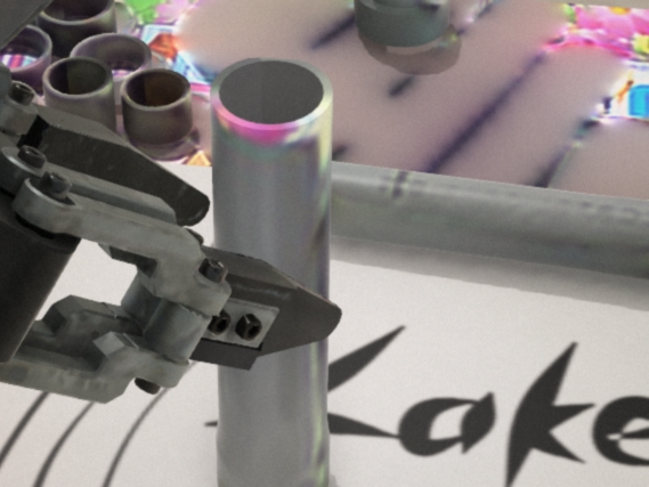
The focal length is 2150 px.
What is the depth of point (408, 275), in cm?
59.5
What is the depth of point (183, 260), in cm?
39.9
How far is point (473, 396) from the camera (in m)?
0.560
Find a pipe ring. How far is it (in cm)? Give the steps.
Location: (176, 102)
Opposite edges: (122, 109), (191, 104)
Size in pixels = sqrt((191 - 122)^2 + (109 - 104)^2) = 69 px
Actual size: about 2.1 cm
Distance from the camera = focal length * actual size / size in pixels = 2150 * 2.1 / 69 = 65.4 cm
